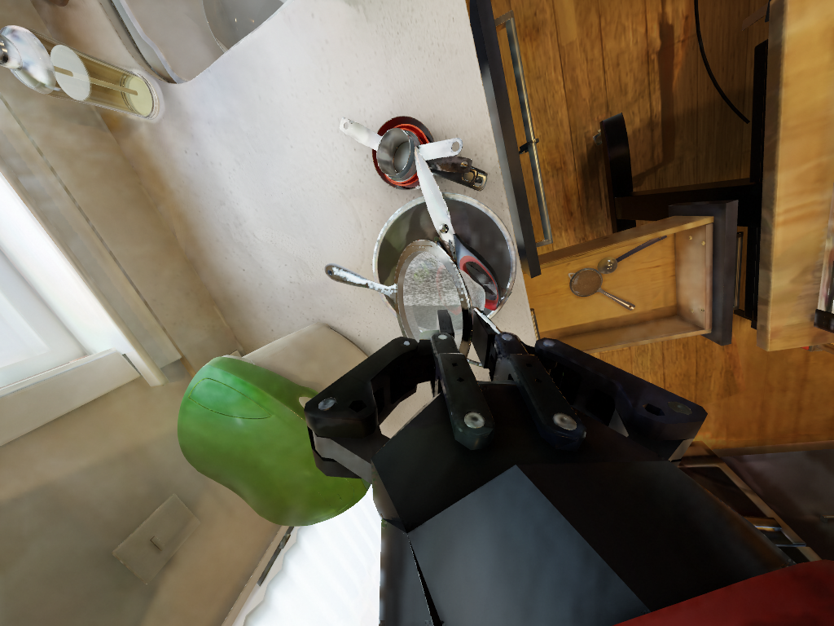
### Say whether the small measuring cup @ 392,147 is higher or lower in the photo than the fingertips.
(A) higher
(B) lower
(A) higher

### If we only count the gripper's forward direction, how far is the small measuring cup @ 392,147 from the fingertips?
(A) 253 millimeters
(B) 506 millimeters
(A) 253 millimeters

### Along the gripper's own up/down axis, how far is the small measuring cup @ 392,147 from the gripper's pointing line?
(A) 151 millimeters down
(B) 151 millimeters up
(B) 151 millimeters up

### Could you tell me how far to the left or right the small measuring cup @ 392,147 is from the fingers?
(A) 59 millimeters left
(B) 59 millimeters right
(A) 59 millimeters left

